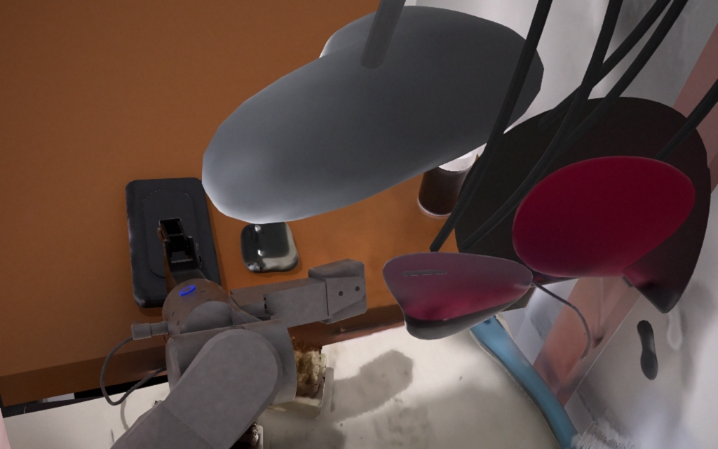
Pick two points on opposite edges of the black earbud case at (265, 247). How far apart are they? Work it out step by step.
Actual span ≈ 5.6 cm
Endpoints: (240, 249), (295, 246)
Apparent span = sqrt((295 - 240)^2 + (249 - 246)^2) = 55 px
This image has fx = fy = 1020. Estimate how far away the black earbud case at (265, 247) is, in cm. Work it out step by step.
Depth = focal length * actual span / apparent span = 1020 * 5.6 / 55 = 103.9 cm
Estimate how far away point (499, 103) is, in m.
0.708
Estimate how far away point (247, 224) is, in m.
1.049
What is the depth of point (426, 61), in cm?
68.4
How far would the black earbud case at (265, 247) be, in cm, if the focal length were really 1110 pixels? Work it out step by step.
Depth = focal length * actual span / apparent span = 1110 * 5.6 / 55 = 113.0 cm
